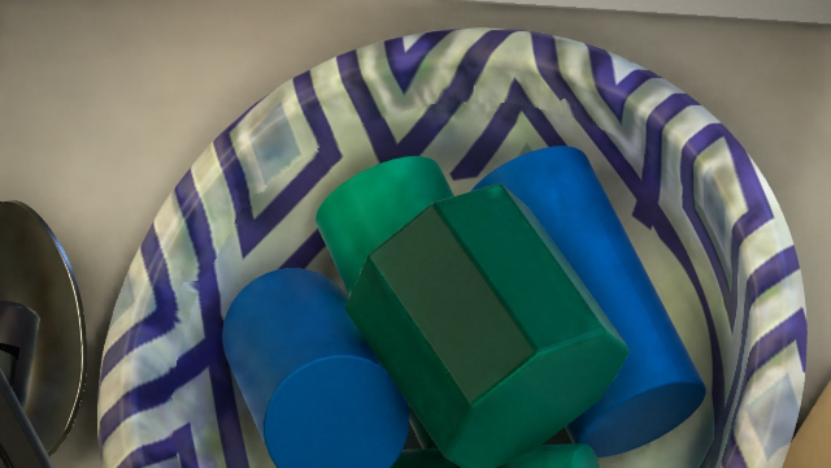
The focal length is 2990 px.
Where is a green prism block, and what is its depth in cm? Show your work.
Position in the image: (497, 303)
Edge pixels: (409, 221), (558, 432)
Size in the image = √((558 - 409)² + (432 - 221)²) = 258 px
Physical size ≈ 5.3 cm
Depth = focal length × physical size / size in the image = 2990 × 5.3 / 258 = 61.4 cm
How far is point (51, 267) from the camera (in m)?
0.669
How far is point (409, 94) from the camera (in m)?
0.644
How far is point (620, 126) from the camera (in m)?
0.627
